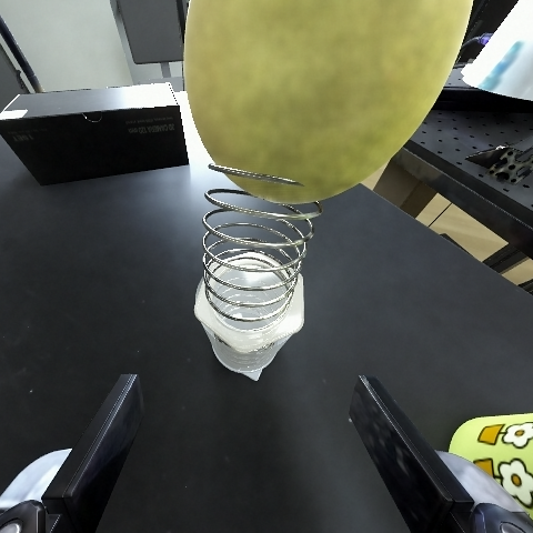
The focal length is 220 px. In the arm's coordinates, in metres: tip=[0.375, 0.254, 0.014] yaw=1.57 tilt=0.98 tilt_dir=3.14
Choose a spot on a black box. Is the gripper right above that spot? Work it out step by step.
Black box: at (46, 103)
Spot straight below the gripper: (241, 387)
Gap right in the image ≈ -0.235 m
Gap up in the image ≈ 0.293 m
Image right, in the arm's axes = (cos(yaw), sin(yaw)) = (cos(1.57), sin(1.57)) = (0.001, 1.000)
Image up, in the arm's axes = (-sin(yaw), cos(yaw)) = (-1.000, 0.001)
Move = gap right × image right + gap up × image up = -0.235 × (0.001, 1.000) + 0.293 × (-1.000, 0.001) = (-0.293, -0.235) m
Target = tip + move = (0.375, 0.254) + (-0.293, -0.235) = (0.082, 0.019) m
Length of the move = √((-0.293)² + (-0.235)²) = 0.376 m
Lined up (within 0.02 m)? 0.376 ≥ 0.02, so no
